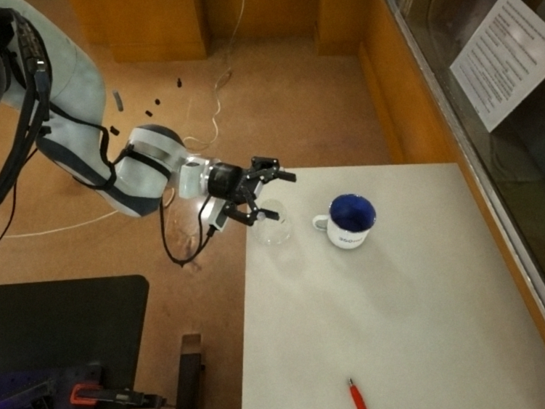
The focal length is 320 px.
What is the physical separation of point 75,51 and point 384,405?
0.701m

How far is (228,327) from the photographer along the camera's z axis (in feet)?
4.505

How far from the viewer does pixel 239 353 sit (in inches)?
51.76

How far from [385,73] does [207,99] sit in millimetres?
1213

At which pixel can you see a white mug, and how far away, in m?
(353, 209), 0.735 m

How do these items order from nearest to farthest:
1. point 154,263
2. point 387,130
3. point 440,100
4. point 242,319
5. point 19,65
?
1. point 19,65
2. point 440,100
3. point 242,319
4. point 154,263
5. point 387,130

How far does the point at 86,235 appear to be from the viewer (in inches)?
64.66

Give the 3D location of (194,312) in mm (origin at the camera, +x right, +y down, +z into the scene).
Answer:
(-346, 472, 1412)

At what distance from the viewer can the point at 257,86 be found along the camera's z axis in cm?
233.2

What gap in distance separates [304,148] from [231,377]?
1289 millimetres

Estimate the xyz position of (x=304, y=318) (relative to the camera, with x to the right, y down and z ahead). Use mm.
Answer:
(63, 226, 639)

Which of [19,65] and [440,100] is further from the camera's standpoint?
[440,100]

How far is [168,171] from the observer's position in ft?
2.006

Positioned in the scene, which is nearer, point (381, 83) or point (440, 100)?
point (440, 100)

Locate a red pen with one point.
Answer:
[358,400]

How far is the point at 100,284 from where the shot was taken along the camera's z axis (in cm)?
60.9

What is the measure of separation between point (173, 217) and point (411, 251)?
1288mm

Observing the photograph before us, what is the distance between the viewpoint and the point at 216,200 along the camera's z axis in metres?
0.707

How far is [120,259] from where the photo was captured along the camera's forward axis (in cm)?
156.0
